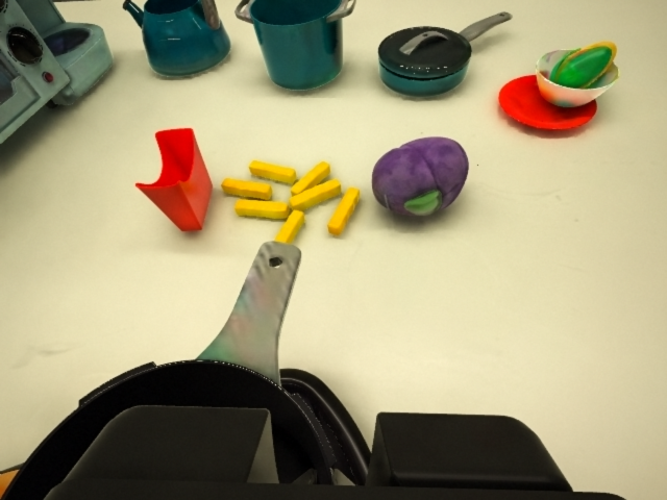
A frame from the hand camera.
Find the distance between the red box at 189,171 and the camera. (Unit: millimetres)
375 millimetres
When you look at this picture and think about how far things are from the camera, which would you say is nearer, the red plate at 540,110 or the teal kettle at 189,45?
the red plate
Please report how much more distance separates the camera from the yellow fry at 311,194 than from the spot at pixel 360,398. (Unit: millimetres)
100 millimetres
camera to the spot at pixel 469,319 distance pls
(Unit: millimetres)
281 millimetres
What's the z-distance of the spot at pixel 82,157 from the camera? (Unit: millimetres)
442 millimetres
What depth would a depth sensor at the camera report for the spot at pixel 512,360? (Unit: millimetres)
260 millimetres
distance camera the spot at pixel 300,299
(Unit: millimetres)
304 millimetres
I want to know how far the spot at pixel 570,439 is from the camera. (Unit: millimetres)
230 millimetres
